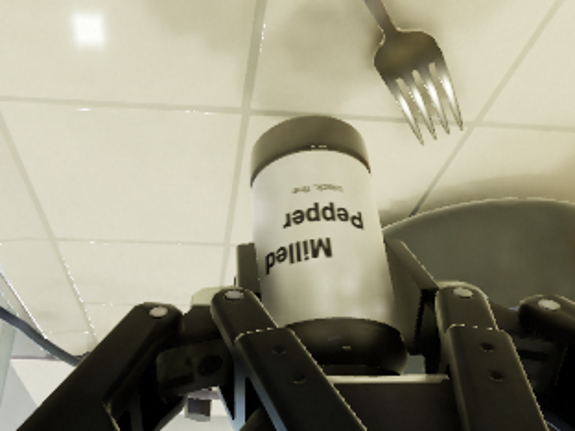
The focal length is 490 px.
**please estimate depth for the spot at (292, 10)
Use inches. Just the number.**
7.3

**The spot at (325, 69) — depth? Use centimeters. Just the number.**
20.7

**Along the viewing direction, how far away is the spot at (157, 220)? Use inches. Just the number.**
11.2

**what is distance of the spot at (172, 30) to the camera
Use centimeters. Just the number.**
18.6

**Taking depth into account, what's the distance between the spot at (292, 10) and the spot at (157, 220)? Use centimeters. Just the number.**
14.9

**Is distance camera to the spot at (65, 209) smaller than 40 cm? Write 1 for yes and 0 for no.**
1

